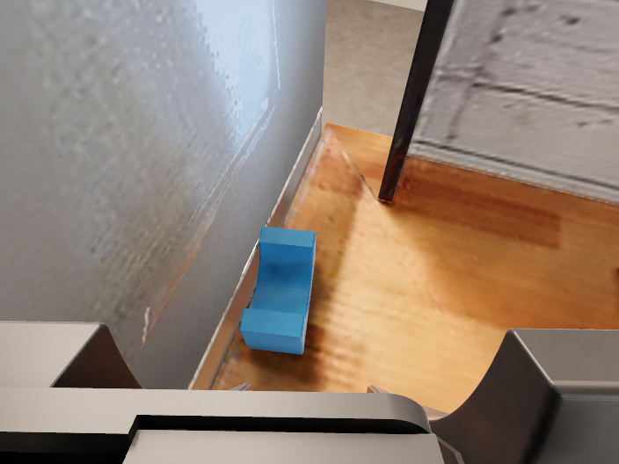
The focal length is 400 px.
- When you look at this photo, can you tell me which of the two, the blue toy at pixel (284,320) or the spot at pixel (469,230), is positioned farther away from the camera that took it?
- The spot at pixel (469,230).
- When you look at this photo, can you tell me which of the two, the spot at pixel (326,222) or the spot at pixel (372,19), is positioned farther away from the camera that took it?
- The spot at pixel (372,19).
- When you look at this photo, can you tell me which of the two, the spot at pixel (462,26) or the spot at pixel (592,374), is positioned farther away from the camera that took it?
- The spot at pixel (462,26).
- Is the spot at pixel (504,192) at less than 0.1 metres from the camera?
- Nope.
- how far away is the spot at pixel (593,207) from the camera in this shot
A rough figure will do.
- 0.26 metres.
